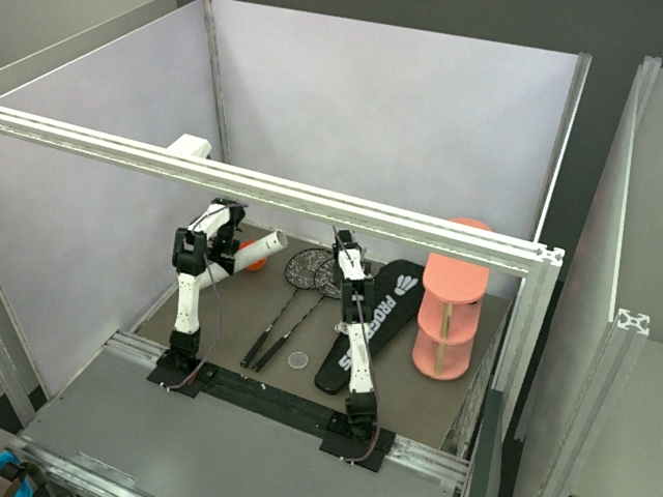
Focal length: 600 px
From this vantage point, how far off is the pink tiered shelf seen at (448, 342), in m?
About 1.83 metres
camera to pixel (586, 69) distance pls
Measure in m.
About 1.60 metres
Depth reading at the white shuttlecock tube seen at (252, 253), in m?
About 2.08 metres
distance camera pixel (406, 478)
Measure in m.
About 1.68 metres
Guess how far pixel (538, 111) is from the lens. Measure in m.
About 1.82 metres
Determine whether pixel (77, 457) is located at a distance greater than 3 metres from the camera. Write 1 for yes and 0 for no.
0
